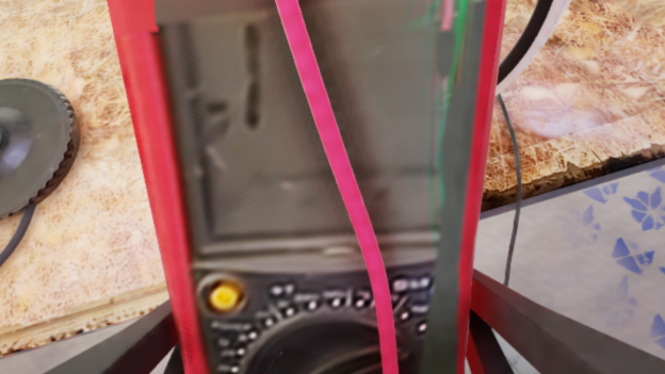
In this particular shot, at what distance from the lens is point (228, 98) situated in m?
0.066

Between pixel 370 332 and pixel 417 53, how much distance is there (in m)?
0.063

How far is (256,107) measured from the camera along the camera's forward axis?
67 millimetres

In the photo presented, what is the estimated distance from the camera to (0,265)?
0.948 feet

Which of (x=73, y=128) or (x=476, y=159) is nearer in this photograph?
(x=476, y=159)

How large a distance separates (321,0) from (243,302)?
0.067 m

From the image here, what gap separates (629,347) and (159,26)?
10.4 centimetres

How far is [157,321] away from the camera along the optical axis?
78mm

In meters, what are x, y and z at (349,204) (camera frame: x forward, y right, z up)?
(0.065, 0.003, -0.003)

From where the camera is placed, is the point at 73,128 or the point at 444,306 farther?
the point at 73,128

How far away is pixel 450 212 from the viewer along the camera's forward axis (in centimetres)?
7.1

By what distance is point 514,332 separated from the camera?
0.074 meters

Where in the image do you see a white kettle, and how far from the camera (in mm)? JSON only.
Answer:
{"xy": [507, 72], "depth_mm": 235}

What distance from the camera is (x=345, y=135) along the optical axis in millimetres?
68

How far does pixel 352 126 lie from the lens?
0.221 feet

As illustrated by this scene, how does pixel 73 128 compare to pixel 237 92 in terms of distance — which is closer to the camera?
pixel 237 92

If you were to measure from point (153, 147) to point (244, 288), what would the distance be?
3.7 cm

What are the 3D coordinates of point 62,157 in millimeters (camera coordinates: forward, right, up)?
(309, -255, 28)
